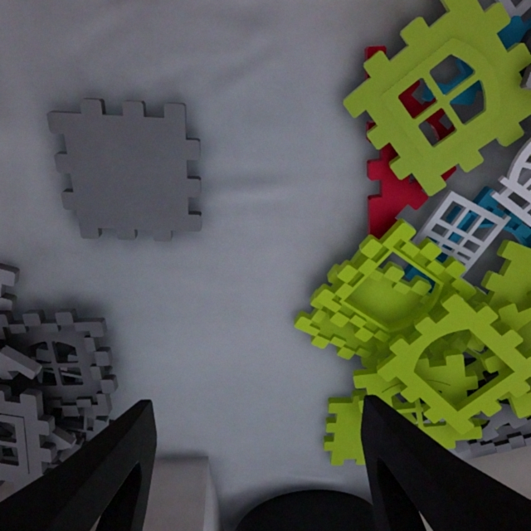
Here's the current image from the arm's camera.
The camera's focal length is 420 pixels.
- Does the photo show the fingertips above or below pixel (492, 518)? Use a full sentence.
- The fingertips appear above pixel (492, 518) in the photo.
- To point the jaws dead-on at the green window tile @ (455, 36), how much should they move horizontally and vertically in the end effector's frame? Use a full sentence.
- For the TCP to aim directly at the green window tile @ (455, 36), the required in-plane correction is 63 mm right and 93 mm up.
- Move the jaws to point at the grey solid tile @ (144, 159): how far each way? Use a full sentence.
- In the plane perpendicular to the gripper's axis, the tool must move to align with the grey solid tile @ (144, 159) by 41 mm left and 54 mm up.
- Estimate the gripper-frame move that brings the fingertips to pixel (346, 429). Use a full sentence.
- To bring the fingertips to pixel (346, 429), the gripper must move 47 mm right, 91 mm down and 86 mm forward.
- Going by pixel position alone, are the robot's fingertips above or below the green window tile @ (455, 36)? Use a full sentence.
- In the picture, the robot's fingertips are below the green window tile @ (455, 36).
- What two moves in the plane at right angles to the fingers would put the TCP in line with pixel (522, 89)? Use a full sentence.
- In the plane perpendicular to the gripper's axis, the tool must move to align with pixel (522, 89) by 87 mm right and 78 mm up.
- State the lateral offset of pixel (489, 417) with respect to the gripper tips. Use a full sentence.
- The sideways correction needed to align the end effector with pixel (489, 417) is 108 mm right.
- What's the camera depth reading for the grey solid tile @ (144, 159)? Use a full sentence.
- From the viewpoint of this photo, the grey solid tile @ (144, 159) is 155 mm away.
